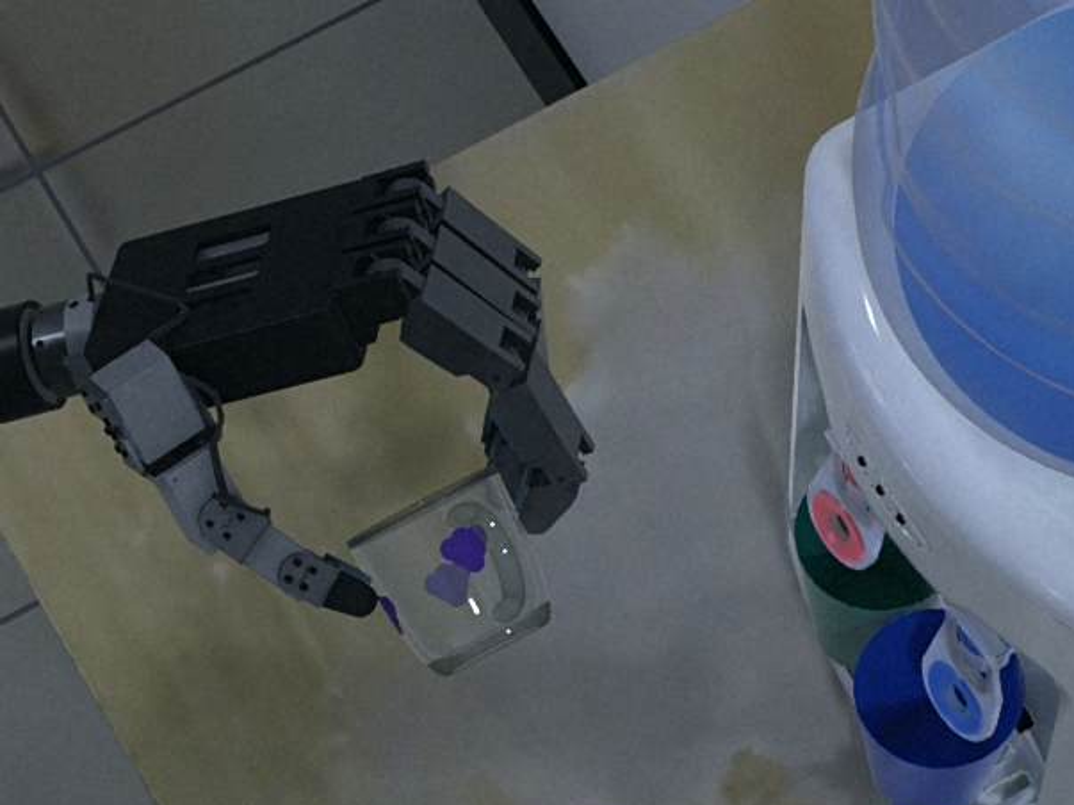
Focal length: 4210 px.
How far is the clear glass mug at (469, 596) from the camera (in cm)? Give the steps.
Real size ~ 7.3 cm
Edge pixels: (418, 500), (497, 649)
Apparent size = sqrt((497 - 418)**2 + (649 - 500)**2) = 169 px
Depth = focal length * real size / apparent size = 4210 * 7.3 / 169 = 181.9 cm
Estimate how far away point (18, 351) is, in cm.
184.1
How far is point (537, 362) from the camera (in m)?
1.81
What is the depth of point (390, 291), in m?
1.77
